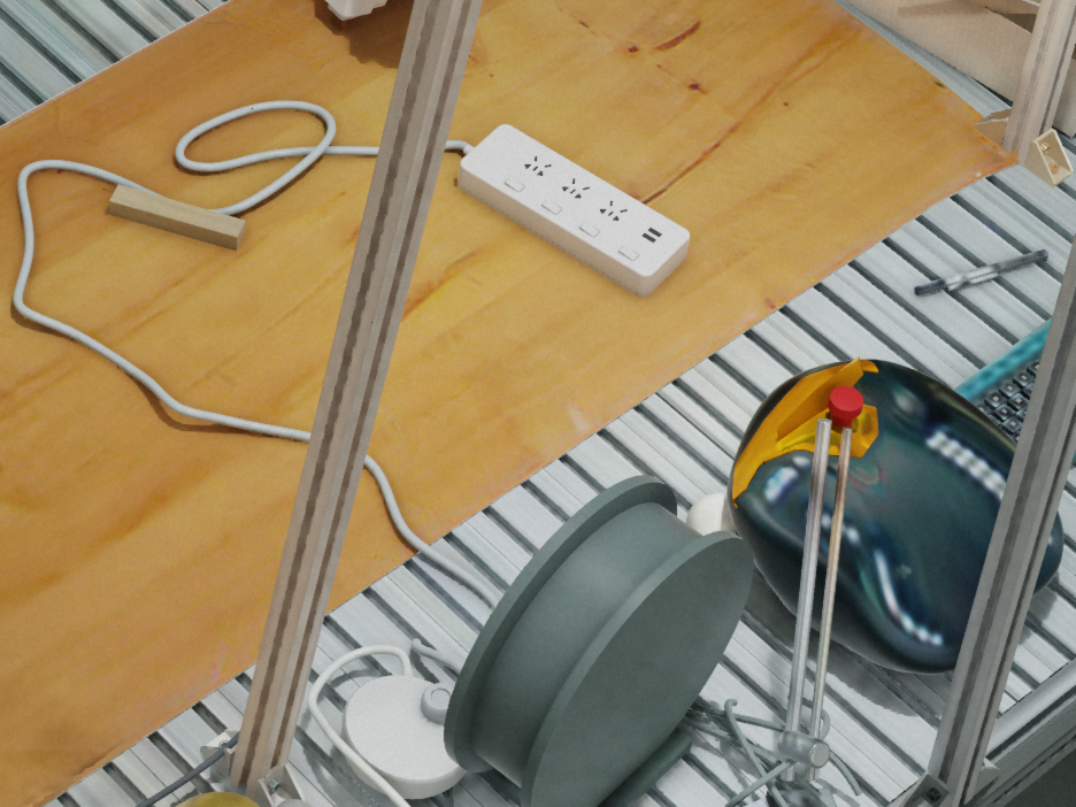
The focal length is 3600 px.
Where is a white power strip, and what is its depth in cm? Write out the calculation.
Pixel: (519, 162)
Endpoints: (466, 145), (673, 270)
Span in the image = √((673 - 466)² + (270 - 145)²) = 242 px
Actual span ≈ 22.2 cm
Distance from the camera = focal length · actual span / span in the image = 3600 · 22.2 / 242 = 330.2 cm
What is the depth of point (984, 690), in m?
2.677
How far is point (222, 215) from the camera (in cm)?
317.9
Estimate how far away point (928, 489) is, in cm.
291.8
